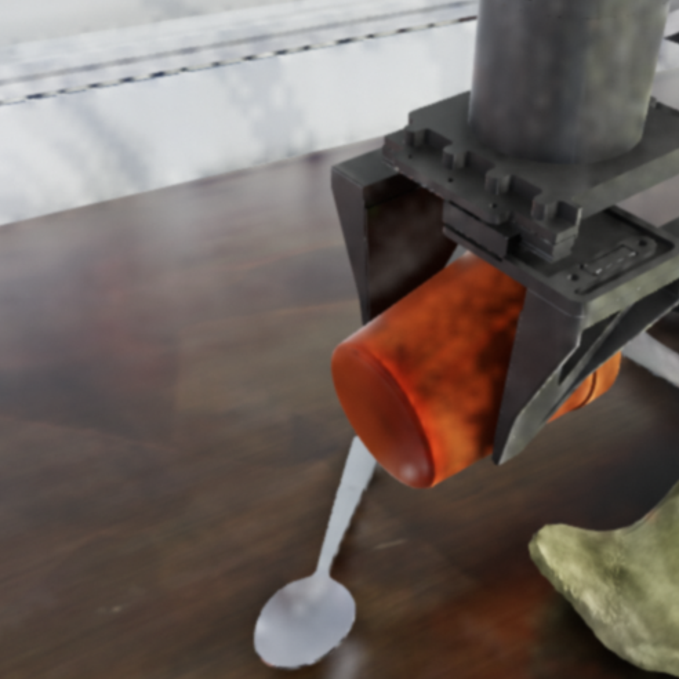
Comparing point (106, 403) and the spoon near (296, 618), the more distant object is point (106, 403).
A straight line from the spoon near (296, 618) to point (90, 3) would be 61.4 centimeters long.
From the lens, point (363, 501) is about 40.4 centimeters away.
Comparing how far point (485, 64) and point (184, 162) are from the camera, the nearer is point (485, 64).
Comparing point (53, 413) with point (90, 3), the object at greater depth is point (90, 3).
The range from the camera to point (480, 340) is 32.4 centimeters.
